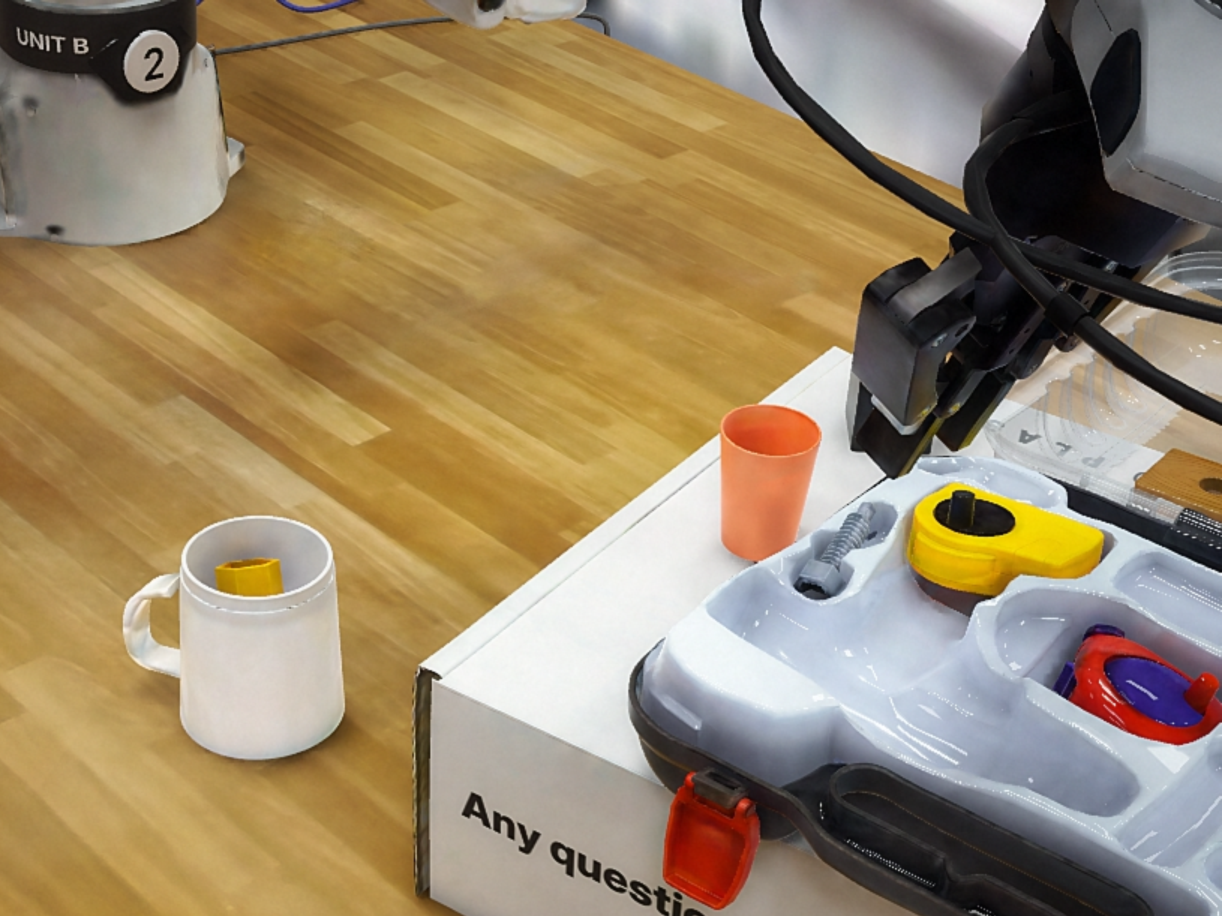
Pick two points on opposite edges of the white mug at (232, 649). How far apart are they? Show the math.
True span: about 10.3 cm
Endpoints: (223, 520), (240, 758)
Span in pixels = sqrt((240 - 223)^2 + (758 - 520)^2) = 239 px
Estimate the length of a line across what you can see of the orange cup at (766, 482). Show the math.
True span: about 3.5 cm
Endpoints: (720, 482), (809, 482)
Span in pixels = 809 - 720 = 89 px
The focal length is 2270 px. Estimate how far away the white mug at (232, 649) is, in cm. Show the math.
Depth = focal length * true span / span in pixels = 2270 * 10.3 / 239 = 97.8 cm
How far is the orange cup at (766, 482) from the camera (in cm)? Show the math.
Depth = focal length * true span / span in pixels = 2270 * 3.5 / 89 = 89.3 cm
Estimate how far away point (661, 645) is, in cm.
79.2
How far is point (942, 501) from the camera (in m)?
0.848
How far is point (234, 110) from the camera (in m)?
1.565
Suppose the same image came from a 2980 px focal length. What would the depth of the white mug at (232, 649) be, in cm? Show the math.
Depth = focal length * true span / span in pixels = 2980 * 10.3 / 239 = 128.4 cm
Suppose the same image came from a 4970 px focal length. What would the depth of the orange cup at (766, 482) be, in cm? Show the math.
Depth = focal length * true span / span in pixels = 4970 * 3.5 / 89 = 195.4 cm
